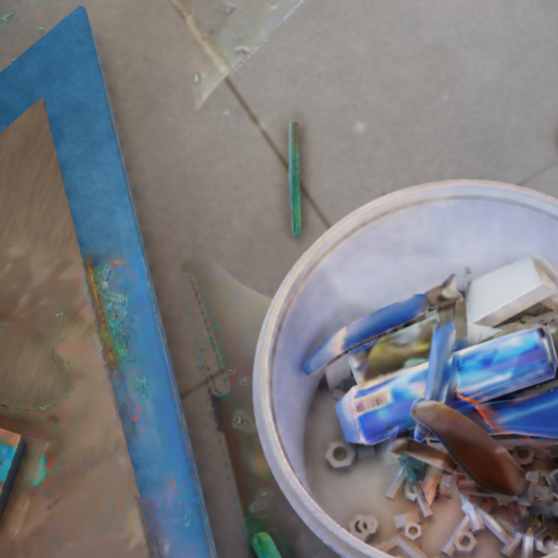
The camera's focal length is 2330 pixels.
Measured from the camera, the brown curved handle at pixel x=498, y=465 is 4.1 ft away.
The distance from the camera to point x=226, y=305 is 4.6 ft.
Measured in 3D, the distance from the green stick at pixel x=295, y=176 to the small white box at pixel x=504, y=289 is 0.6 ft.
In camera coordinates, point x=358, y=157 has a depth of 4.6 ft.
Point x=421, y=324 lies at roughly 4.2 ft from the camera.
Measured from the camera, the small white box at pixel x=504, y=289 is 4.1 ft away.
The 3D distance between point x=225, y=231 and the brown curved handle at pixel x=498, y=465 comes to 0.8 ft.
